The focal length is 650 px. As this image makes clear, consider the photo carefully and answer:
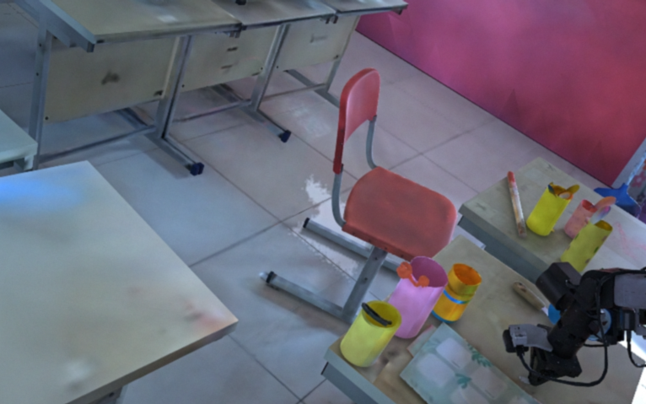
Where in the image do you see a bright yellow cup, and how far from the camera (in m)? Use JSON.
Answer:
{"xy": [541, 220], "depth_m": 1.733}

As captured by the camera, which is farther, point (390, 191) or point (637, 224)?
point (390, 191)

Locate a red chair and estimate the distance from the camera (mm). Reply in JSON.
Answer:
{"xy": [382, 196], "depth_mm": 2252}

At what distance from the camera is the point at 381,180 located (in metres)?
2.335

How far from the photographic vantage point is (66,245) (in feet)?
3.733

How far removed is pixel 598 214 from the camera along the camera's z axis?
158.9 cm

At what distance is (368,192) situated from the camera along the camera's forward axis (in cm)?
223.2

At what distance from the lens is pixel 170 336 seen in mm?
1059

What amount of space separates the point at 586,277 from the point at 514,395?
0.860 feet

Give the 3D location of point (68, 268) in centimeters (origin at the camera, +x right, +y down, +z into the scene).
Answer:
(-42.7, 11.2, 109.8)

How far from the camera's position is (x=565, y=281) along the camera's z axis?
3.822 feet

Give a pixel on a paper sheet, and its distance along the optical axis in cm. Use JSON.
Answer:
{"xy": [415, 345], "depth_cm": 122.9}

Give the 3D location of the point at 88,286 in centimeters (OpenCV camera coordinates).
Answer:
(-38.8, 14.0, 108.3)

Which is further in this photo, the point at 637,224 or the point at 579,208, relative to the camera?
the point at 637,224

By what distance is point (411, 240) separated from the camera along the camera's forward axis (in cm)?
208.3

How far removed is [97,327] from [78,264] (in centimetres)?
14.3

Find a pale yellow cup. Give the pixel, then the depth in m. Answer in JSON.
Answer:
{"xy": [591, 238], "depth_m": 1.606}

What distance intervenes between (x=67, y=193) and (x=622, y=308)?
1090 millimetres

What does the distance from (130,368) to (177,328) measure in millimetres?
113

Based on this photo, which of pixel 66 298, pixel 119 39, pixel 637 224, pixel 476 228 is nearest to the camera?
pixel 66 298

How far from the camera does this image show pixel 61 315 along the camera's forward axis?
3.341ft

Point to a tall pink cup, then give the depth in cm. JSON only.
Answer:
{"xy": [414, 297], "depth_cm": 118.1}

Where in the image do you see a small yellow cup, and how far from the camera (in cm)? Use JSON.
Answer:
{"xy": [369, 318], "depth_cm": 115.5}
